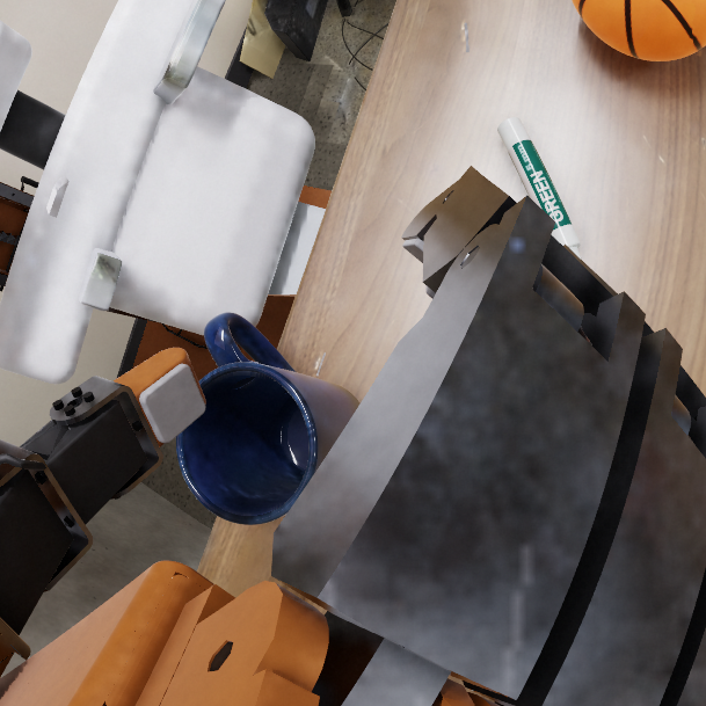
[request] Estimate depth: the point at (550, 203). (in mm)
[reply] I'd say 300 millimeters.
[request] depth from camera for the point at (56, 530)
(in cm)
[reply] About 14.4 centimeters.
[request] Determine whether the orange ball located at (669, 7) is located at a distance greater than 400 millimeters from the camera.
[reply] No
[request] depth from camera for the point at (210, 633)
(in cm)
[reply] Its depth is about 6.2 centimeters.
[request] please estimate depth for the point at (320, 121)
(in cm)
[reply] Approximately 140.2 centimeters.
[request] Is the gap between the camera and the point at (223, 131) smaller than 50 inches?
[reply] Yes
